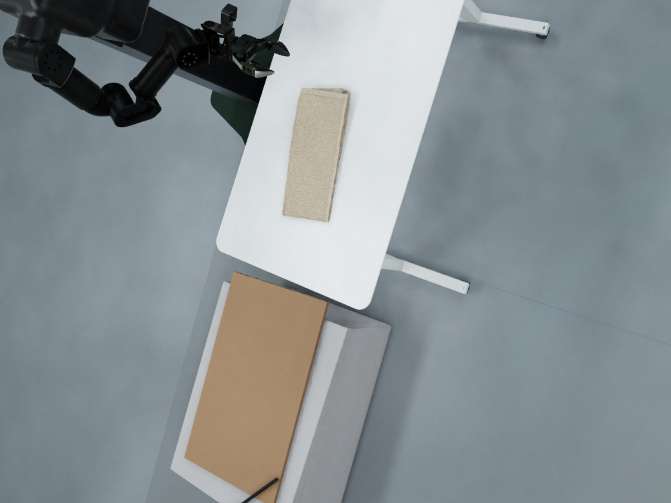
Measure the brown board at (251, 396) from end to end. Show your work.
True size ≈ 73.5 cm
Edge pixels: (229, 483), (281, 286)
Apparent size = √((281 − 229)² + (483 − 286)²) = 204 px
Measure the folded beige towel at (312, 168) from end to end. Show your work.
True size ≈ 39.3 cm
Edge pixels: (304, 218), (326, 88)
Apparent size = √((326 − 304)² + (218 − 88)²) = 132 px
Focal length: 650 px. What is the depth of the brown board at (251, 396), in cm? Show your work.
Distance from the camera = focal length × true size ÷ apparent size = 650 × 73.5 ÷ 204 = 234.2 cm
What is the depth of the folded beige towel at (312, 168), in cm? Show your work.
Distance from the camera = focal length × true size ÷ apparent size = 650 × 39.3 ÷ 132 = 193.5 cm
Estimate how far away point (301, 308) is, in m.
2.375
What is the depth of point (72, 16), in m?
1.660
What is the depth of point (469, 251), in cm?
252.1
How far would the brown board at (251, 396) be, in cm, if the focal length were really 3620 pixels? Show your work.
Distance from the camera = focal length × true size ÷ apparent size = 3620 × 73.5 ÷ 204 = 1304.3 cm
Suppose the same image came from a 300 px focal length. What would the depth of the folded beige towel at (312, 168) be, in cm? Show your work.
Distance from the camera = focal length × true size ÷ apparent size = 300 × 39.3 ÷ 132 = 89.3 cm
